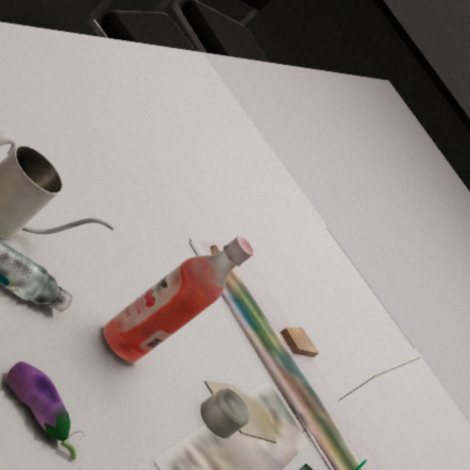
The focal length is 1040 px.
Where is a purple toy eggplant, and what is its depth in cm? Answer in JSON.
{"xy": [36, 393], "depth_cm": 109.9}
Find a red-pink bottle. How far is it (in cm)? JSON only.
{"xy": [191, 289], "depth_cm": 125.6}
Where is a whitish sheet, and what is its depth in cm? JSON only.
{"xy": [234, 468], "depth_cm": 137.7}
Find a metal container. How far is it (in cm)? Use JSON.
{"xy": [11, 182], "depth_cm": 121.7}
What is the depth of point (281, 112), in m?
2.59
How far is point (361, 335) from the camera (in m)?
2.09
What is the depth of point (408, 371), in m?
2.19
